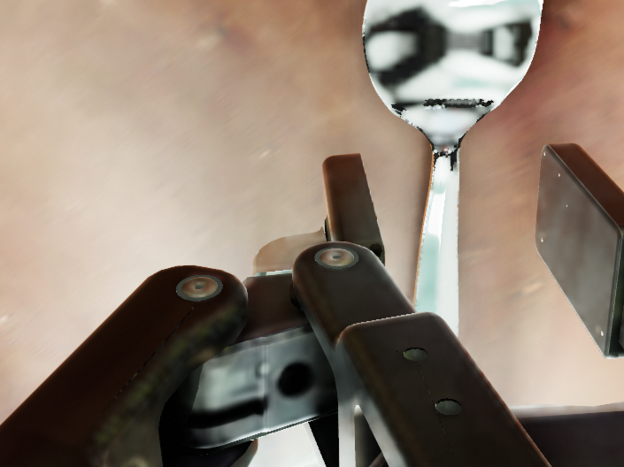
(1) Tell me which way, left or right, the TCP should go for the point at (x=189, y=153).
Solution: left
(2) To get the tool pointing straight at the spoon, which way do I go and by how much in centimetres? Roughly is fine.
Solution: right by 0, up by 3
(3) how much do i slide the jaws over and up or down so they're lined up on the point at (x=425, y=205)
Measure in centimetres. Roughly is fine.
Solution: left by 0, down by 1
